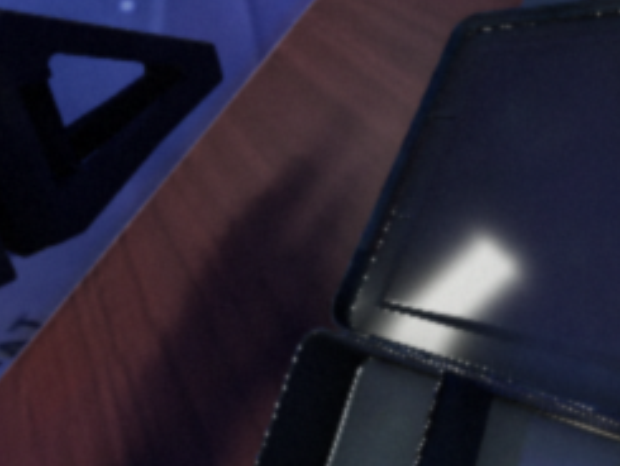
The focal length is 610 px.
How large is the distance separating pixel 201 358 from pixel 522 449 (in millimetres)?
172

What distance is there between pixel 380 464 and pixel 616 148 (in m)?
0.140

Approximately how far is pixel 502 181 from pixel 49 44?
0.155m

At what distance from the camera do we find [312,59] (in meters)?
0.353

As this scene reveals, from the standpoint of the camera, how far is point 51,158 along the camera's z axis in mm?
186

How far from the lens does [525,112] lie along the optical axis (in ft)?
0.752

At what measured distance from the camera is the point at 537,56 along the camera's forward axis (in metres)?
0.239

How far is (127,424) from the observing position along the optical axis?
1.099 feet

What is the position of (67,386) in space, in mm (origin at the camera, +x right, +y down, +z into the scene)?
(-137, 86, 387)

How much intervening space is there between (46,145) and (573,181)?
168mm

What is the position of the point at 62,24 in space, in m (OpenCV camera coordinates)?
(-0.068, -0.059, 0.176)

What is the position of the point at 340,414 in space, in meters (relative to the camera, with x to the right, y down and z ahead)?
(0.013, 0.069, 0.244)

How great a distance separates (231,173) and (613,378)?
24.7cm

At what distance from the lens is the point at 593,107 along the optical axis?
0.688 feet

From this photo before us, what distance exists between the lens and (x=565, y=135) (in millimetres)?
212

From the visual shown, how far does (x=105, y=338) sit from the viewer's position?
38.1 centimetres

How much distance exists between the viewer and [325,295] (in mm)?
277

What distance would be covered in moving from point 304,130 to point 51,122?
0.543 feet
